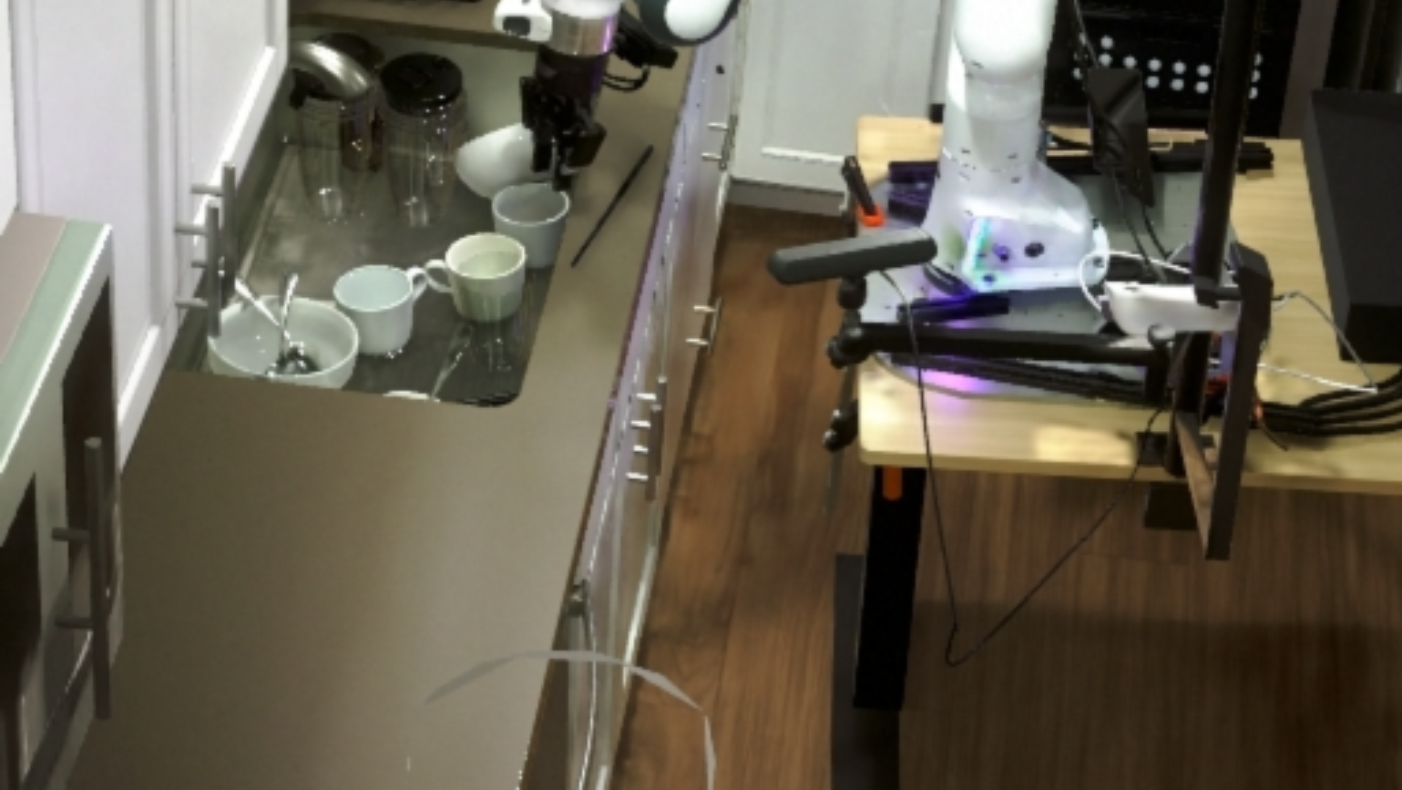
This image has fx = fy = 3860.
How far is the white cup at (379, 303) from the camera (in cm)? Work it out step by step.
True size ≈ 10.7 cm
Endpoints: (379, 265), (379, 357)
Size in pixels = 357 - 265 = 92 px
Depth = focal length · true size / size in pixels = 3860 · 10.7 / 92 = 448.9 cm
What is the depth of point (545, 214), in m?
4.53
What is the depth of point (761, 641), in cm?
510.5
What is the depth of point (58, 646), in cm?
265.8
